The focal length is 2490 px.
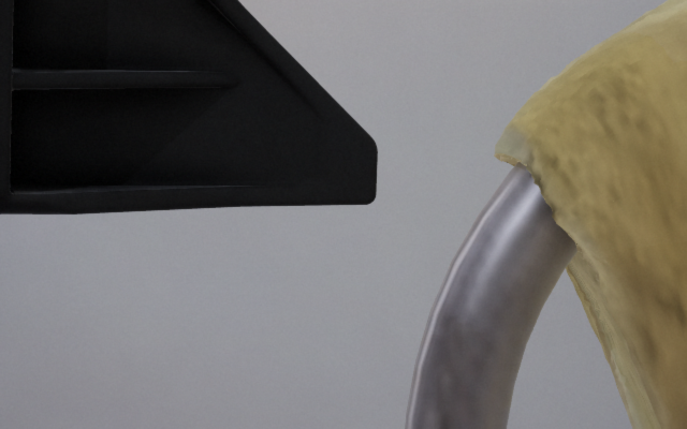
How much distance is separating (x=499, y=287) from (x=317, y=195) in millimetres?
73

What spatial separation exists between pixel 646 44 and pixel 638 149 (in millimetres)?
24

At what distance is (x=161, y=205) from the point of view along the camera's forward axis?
0.458m

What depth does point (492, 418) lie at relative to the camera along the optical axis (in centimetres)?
53.9

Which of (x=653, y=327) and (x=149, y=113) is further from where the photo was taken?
(x=653, y=327)

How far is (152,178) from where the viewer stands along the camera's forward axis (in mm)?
465

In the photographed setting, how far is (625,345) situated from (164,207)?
15.5 cm

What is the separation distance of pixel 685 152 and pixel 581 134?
2.2cm

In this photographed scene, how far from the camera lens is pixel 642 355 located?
523mm

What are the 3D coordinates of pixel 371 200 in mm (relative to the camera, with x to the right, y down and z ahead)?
(5, -3, 481)

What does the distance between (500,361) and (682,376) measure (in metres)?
0.040

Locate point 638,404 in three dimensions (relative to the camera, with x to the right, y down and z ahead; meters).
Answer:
(0.067, 0.043, 0.561)

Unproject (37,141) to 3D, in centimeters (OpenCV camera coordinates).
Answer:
(-5.6, -1.4, 45.7)

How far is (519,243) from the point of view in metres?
0.534

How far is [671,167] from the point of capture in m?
0.523

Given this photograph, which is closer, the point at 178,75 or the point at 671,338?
the point at 178,75

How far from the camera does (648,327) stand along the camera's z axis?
0.522m

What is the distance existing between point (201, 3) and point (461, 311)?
0.107 metres

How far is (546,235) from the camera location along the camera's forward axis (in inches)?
21.05

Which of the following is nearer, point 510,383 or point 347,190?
point 347,190

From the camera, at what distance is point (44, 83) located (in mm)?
443
